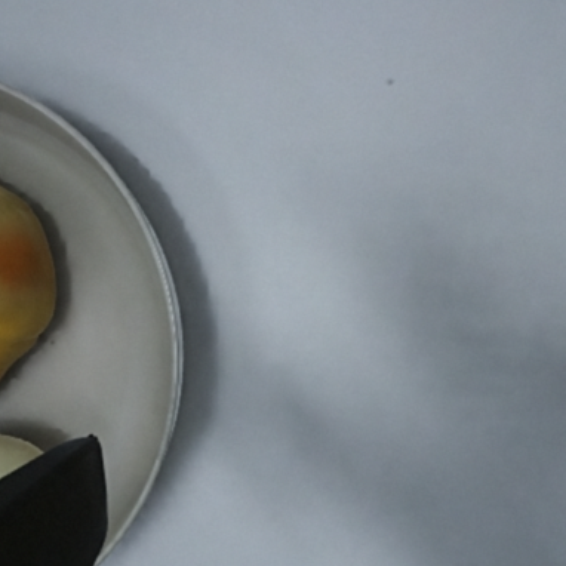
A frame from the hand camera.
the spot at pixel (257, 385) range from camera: 24.4cm
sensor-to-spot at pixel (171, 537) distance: 24.8cm
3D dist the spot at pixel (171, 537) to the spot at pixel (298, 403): 7.5cm
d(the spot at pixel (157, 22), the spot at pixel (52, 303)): 11.7cm
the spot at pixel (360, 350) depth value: 23.9cm
